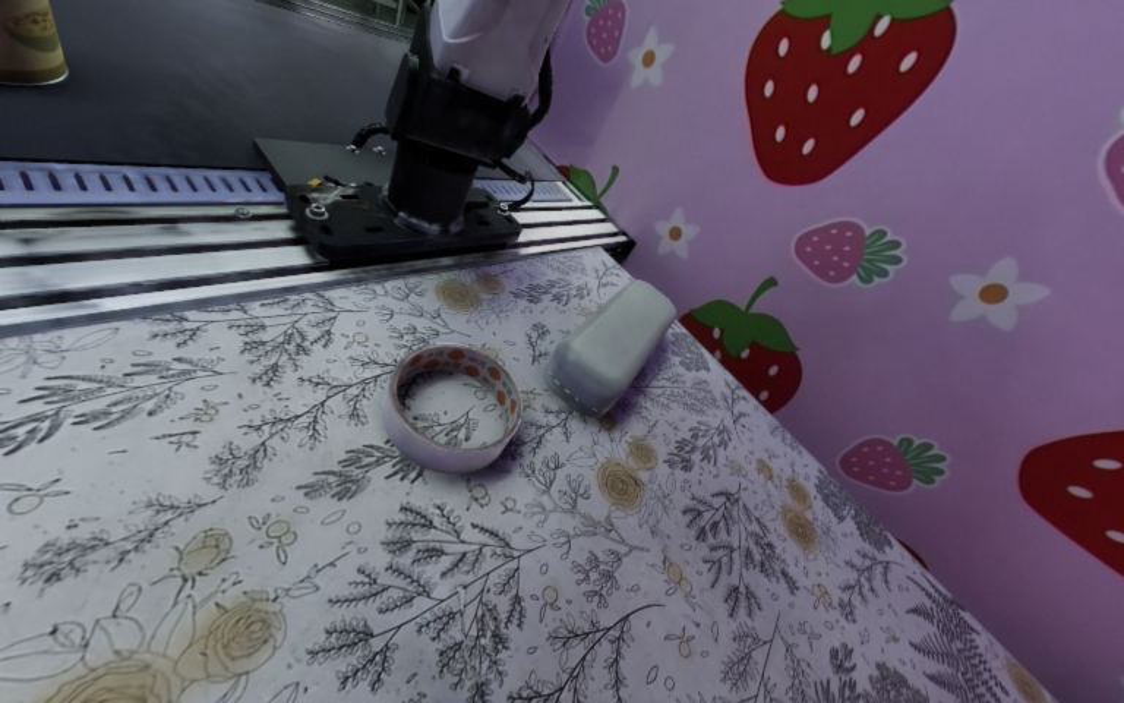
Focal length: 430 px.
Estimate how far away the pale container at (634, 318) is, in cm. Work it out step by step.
True size ≈ 6.1 cm
Opposite edges: (583, 322), (639, 370)
Apparent size = sqrt((639 - 583)^2 + (370 - 322)^2) = 74 px
Distance = focal length * true size / apparent size = 430 * 6.1 / 74 = 35.4 cm
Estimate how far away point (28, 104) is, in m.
0.288
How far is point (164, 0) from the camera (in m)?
0.454
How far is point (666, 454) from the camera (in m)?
0.353
